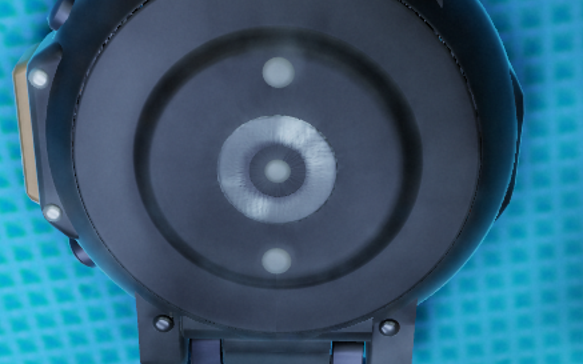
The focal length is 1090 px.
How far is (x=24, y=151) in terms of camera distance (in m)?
0.11

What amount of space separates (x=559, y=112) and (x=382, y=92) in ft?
0.08

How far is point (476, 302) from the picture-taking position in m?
0.13

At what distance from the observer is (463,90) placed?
101 millimetres

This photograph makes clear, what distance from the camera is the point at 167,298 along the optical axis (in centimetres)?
11.1

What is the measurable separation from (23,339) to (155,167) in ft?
0.12

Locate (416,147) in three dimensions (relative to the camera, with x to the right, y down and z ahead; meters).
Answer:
(0.012, -0.003, 0.103)

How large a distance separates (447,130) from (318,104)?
0.50 inches

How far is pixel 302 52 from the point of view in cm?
9.8

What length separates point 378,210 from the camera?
10.5 centimetres

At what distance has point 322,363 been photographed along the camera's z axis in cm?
11.8

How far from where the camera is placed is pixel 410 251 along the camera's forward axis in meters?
0.11

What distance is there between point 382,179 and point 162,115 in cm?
2.1

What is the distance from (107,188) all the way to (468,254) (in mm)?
37

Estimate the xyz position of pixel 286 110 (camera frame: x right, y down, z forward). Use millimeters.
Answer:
(0, -7, 101)

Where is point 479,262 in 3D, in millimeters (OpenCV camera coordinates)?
(22, 9, 124)

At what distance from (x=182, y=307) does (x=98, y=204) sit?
1.4cm

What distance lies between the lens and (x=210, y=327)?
0.373ft
